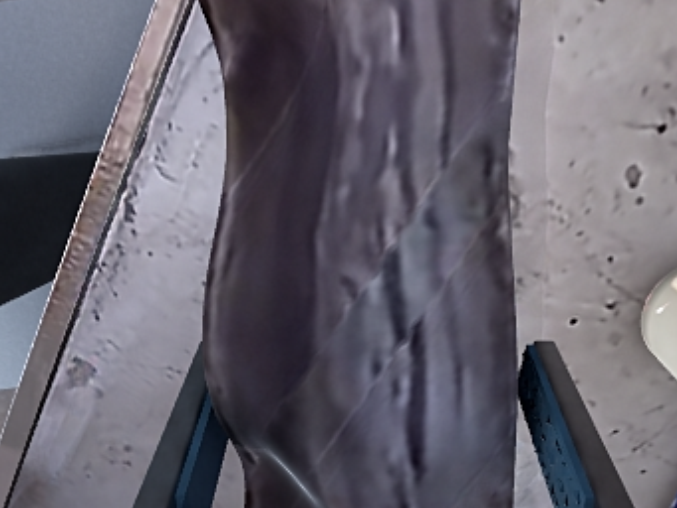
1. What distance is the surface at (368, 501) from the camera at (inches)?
5.2 inches
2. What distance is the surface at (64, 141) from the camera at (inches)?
35.1 inches
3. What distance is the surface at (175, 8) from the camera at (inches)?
11.2 inches
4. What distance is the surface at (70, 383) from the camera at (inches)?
12.7 inches
